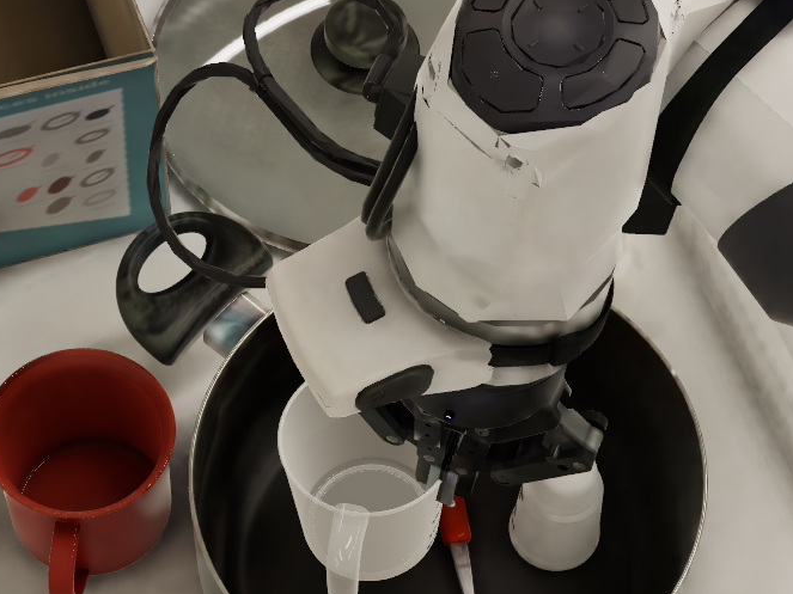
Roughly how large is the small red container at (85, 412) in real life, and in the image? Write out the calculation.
Physical size ≈ 11.2 cm
Edges: (38, 357), (138, 559)
Size in the image = sqrt((138 - 38)^2 + (559 - 357)^2) = 225 px
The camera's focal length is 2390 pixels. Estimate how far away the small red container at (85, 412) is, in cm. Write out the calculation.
Depth = focal length * physical size / size in the image = 2390 * 11.2 / 225 = 119.0 cm
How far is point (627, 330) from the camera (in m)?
1.167
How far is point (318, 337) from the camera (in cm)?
90.0
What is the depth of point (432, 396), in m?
0.960
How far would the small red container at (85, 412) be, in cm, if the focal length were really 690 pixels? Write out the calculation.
Depth = focal length * physical size / size in the image = 690 * 11.2 / 225 = 34.3 cm
